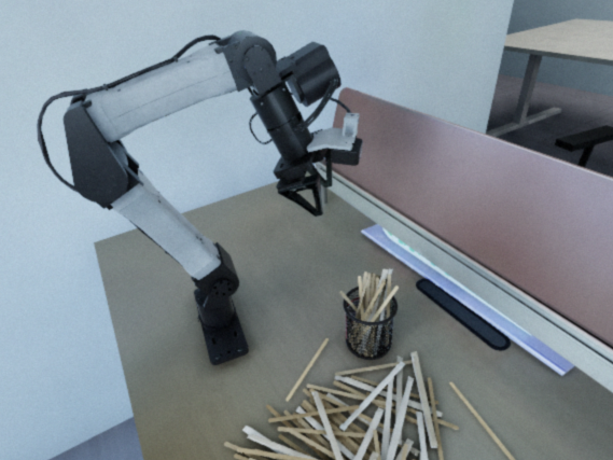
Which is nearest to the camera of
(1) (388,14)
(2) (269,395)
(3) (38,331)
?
(2) (269,395)

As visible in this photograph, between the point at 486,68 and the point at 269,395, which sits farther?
the point at 486,68

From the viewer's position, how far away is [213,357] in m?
0.669

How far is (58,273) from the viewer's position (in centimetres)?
100.6

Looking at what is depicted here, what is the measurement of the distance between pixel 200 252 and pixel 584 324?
0.566 meters

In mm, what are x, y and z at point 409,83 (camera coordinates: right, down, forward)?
(354, -503, 1330)

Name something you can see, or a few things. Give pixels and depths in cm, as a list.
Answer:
- black mesh pen cup [380,353]: 67.7 cm

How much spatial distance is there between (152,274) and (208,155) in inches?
14.47

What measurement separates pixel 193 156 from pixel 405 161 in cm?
57.9

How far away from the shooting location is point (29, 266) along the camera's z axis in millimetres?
959

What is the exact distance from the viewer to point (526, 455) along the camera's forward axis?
53.5 cm

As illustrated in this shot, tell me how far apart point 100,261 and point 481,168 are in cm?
87.5

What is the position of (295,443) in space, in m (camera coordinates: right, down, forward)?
(-0.016, 0.312, 0.563)

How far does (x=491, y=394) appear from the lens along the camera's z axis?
23.94 inches

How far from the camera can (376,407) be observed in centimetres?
60.1

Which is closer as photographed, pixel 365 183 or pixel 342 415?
pixel 342 415

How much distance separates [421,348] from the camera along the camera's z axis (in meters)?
0.685

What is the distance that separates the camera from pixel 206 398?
0.630m
